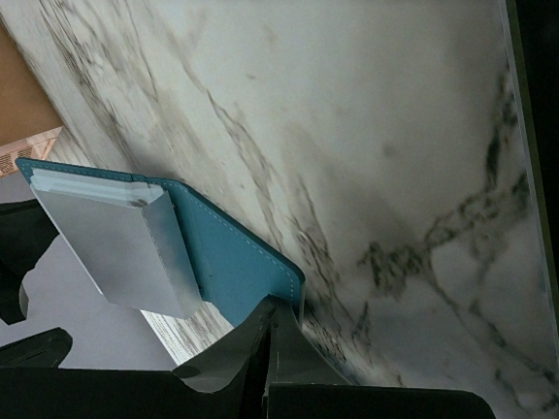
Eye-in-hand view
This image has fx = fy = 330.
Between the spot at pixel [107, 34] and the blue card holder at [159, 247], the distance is 3.8 inches.
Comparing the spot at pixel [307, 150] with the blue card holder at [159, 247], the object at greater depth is the blue card holder at [159, 247].
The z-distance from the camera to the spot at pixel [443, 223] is 2.7 inches.
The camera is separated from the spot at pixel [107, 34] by 5.4 inches.
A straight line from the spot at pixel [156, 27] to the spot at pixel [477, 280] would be 4.6 inches long.
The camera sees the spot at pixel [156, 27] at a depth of 4.3 inches.
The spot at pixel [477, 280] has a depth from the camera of 2.7 inches.
